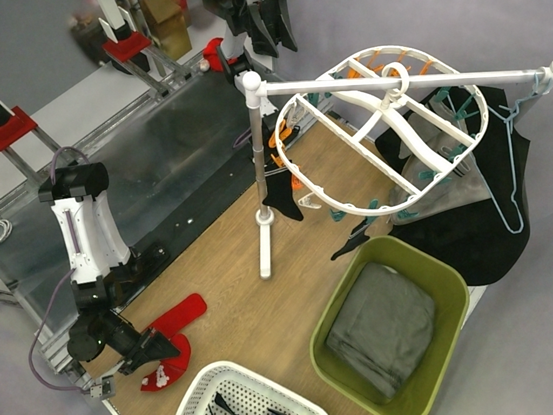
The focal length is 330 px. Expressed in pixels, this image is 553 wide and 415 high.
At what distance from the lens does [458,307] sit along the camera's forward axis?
79.6 cm

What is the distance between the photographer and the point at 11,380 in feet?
2.44

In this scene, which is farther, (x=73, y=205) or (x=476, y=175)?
(x=476, y=175)

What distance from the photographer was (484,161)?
2.350 ft

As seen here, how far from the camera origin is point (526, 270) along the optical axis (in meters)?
0.83

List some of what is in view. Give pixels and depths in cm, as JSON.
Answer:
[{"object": "white oval clip hanger", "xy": [420, 151], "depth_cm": 60.9}, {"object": "gray cloth", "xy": [398, 321], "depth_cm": 84.1}, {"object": "red sock", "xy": [172, 369], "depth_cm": 82.3}, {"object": "metal clothes rack", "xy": [269, 88], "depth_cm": 55.5}, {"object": "white perforated basket", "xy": [300, 410], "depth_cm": 83.0}]

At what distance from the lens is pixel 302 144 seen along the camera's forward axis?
1180 millimetres

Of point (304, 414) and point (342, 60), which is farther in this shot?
point (342, 60)

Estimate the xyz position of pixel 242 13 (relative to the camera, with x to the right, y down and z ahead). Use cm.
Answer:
(-8.0, -46.2, 79.1)

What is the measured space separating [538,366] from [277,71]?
1233mm

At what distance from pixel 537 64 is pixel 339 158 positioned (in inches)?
22.61

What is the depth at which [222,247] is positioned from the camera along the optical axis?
1020 millimetres

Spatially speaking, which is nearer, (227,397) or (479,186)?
(479,186)

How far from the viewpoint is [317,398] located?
0.85 metres

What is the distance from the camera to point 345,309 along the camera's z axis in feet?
2.80

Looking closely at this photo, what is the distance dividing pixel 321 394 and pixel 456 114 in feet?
2.43

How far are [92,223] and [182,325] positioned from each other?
1.241ft

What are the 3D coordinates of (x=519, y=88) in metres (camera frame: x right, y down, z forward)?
(0.562, -0.274, 0.769)
